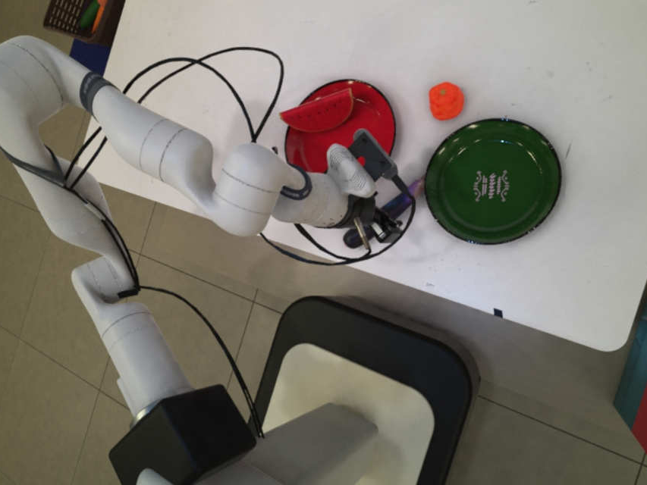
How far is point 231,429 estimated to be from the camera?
2.410ft

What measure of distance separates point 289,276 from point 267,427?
1.671ft

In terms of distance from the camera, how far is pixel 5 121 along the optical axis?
53.3cm

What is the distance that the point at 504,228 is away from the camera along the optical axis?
807 mm

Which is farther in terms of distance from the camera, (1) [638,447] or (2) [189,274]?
(2) [189,274]

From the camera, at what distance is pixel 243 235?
52.2 cm

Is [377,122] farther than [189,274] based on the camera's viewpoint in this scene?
No

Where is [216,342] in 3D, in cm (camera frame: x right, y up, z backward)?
(-39.7, -37.3, -170.6)

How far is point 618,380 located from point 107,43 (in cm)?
168.6

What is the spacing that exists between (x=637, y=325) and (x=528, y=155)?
0.671 meters

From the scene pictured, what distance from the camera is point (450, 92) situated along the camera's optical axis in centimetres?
82.9

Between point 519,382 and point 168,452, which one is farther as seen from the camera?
point 519,382

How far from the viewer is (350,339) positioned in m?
1.234

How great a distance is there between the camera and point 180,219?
184.3cm

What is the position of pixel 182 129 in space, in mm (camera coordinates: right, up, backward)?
(-160, 127, -520)

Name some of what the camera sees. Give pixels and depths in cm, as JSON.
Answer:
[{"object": "green plate", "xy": [498, 195], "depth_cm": 82.0}, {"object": "red watermelon slice", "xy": [305, 116], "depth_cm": 92.9}, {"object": "orange fruit", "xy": [446, 97], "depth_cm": 83.2}]

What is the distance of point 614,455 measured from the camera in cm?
116.2

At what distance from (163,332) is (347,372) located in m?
0.922
